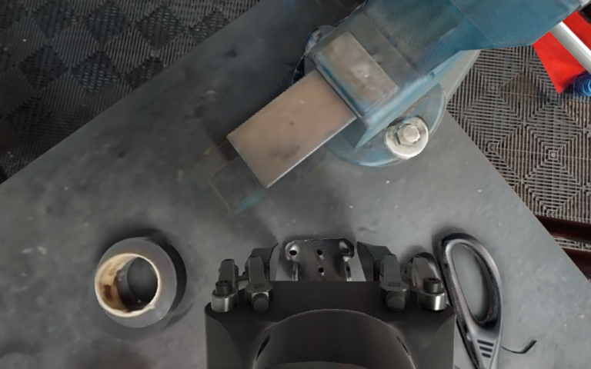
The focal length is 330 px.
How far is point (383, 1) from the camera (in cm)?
17.2
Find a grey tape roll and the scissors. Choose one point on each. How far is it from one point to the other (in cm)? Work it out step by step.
Grey tape roll: at (158, 256), depth ≈ 22.5 cm
Scissors: at (479, 341), depth ≈ 21.8 cm
Gap across the image ≈ 22.5 cm
Depth gap = 22.5 - 21.8 = 0.7 cm
Straight-line distance = √(gap across the image² + depth gap²) = √(22.5² + 0.7²) = 22.5 cm
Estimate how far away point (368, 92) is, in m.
0.181
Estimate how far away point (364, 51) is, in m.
0.184
